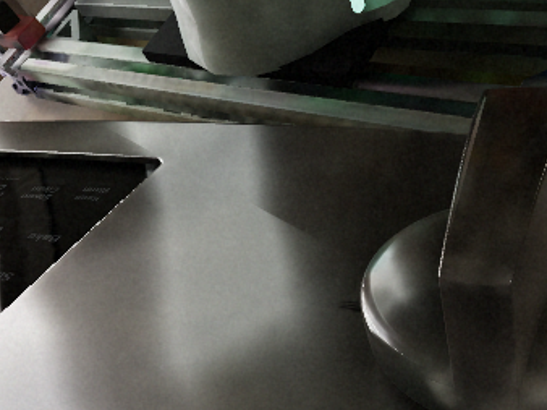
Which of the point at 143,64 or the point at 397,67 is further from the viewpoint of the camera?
the point at 143,64

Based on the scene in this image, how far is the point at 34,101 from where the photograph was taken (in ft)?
1.873

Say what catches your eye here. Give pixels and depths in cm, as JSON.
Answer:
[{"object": "range knob", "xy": [536, 279], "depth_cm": 8.8}]

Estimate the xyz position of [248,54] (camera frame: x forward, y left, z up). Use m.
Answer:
(0.399, 0.015, 0.089)

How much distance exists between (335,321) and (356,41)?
29.1 cm

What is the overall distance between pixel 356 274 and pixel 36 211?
0.387ft

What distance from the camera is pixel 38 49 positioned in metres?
0.553

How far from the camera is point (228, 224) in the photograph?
16.2cm

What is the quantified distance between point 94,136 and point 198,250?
101mm

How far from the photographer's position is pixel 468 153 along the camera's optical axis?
0.323 ft

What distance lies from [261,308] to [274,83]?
30.5cm

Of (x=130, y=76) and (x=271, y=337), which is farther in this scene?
(x=130, y=76)

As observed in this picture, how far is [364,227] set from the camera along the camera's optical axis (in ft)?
0.483

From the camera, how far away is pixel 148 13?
0.528 metres

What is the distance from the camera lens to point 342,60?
0.380 m

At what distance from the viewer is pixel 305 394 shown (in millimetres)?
108

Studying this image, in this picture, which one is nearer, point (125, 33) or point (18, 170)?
point (18, 170)

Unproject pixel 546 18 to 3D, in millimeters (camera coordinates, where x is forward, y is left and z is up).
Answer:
(353, -144, 97)
